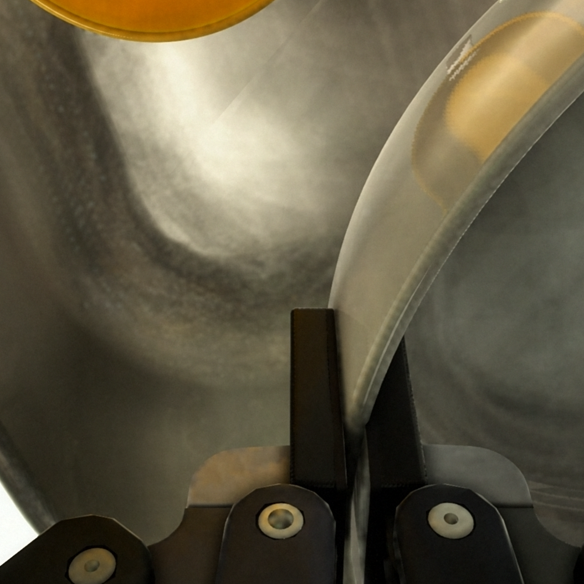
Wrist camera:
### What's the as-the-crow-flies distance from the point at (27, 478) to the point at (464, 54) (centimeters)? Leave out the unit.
17.1

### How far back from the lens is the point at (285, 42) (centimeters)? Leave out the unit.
32.5

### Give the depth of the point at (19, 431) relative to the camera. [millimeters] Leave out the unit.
229

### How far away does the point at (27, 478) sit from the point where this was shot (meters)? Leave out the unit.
0.226

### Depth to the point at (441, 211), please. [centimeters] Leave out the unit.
9.2

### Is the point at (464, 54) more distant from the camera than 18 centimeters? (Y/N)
N.

